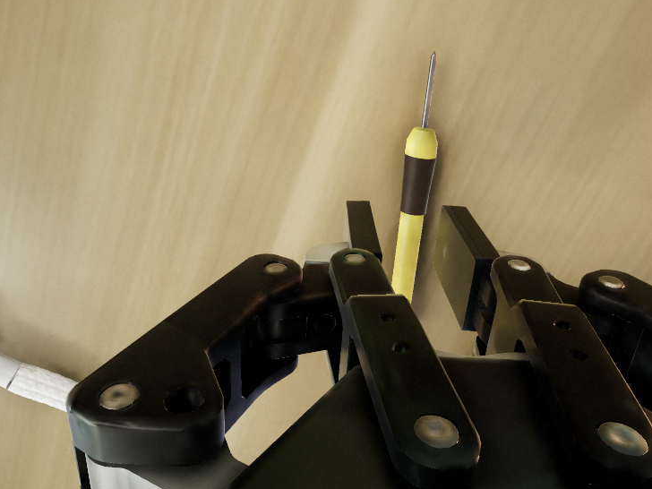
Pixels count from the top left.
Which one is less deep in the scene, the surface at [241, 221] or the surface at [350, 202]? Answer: the surface at [350, 202]
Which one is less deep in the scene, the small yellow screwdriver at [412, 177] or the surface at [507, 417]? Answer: the surface at [507, 417]
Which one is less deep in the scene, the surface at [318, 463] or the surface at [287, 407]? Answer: the surface at [318, 463]
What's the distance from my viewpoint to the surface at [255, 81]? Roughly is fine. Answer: approx. 0.19 metres
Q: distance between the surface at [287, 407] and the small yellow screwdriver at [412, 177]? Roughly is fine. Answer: approx. 0.12 metres
